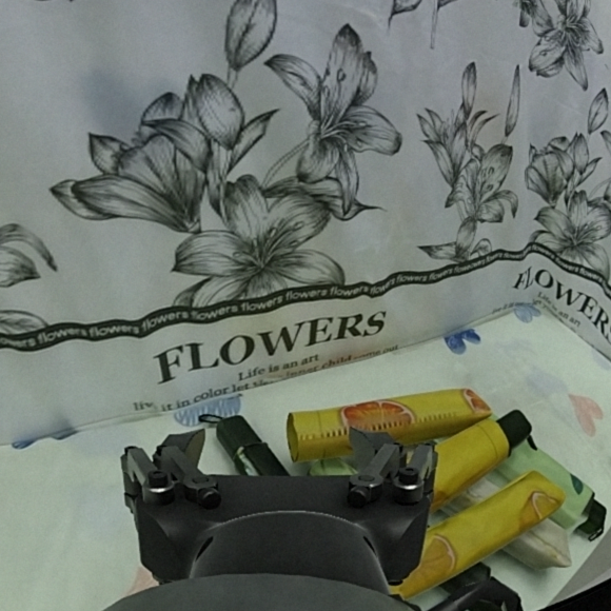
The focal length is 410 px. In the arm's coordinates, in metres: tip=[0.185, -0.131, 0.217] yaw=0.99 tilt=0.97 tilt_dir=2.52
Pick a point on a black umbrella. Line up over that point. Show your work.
Black umbrella: pixel (251, 454)
Where the gripper would land: (261, 552)
Offset right in the picture ≈ -0.013 m
Offset up in the picture ≈ 0.091 m
Picture right, in the arm's axes = (cos(yaw), sin(yaw)) = (cos(0.99), sin(0.99)) = (0.549, 0.836)
Picture up, in the arm's axes = (-sin(yaw), cos(yaw)) = (-0.836, 0.549)
Move = offset right × picture right + offset up × picture up = -0.013 × (0.549, 0.836) + 0.091 × (-0.836, 0.549) = (-0.083, 0.039) m
New position = tip + move = (0.185, -0.131) + (-0.083, 0.039) = (0.102, -0.092) m
Distance to move = √((-0.083)² + 0.039²) = 0.092 m
Already lined up (within 0.02 m)? 0.092 ≥ 0.02, so no
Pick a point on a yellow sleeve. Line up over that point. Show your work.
Yellow sleeve: pixel (478, 538)
Where the gripper would land: (261, 552)
Offset right in the picture ≈ 0.167 m
Offset up in the picture ≈ -0.039 m, after correcting for the viewing angle (in raw pixels, the point is above the landing spot)
Picture right, in the arm's axes = (cos(yaw), sin(yaw)) = (cos(0.99), sin(0.99)) = (0.549, 0.836)
Picture up, in the arm's axes = (-sin(yaw), cos(yaw)) = (-0.836, 0.549)
Move = offset right × picture right + offset up × picture up = 0.167 × (0.549, 0.836) + (-0.039) × (-0.836, 0.549) = (0.124, 0.118) m
New position = tip + move = (0.185, -0.131) + (0.124, 0.118) = (0.309, -0.013) m
Distance to move = √(0.124² + 0.118²) = 0.171 m
Already lined up (within 0.02 m)? 0.171 ≥ 0.02, so no
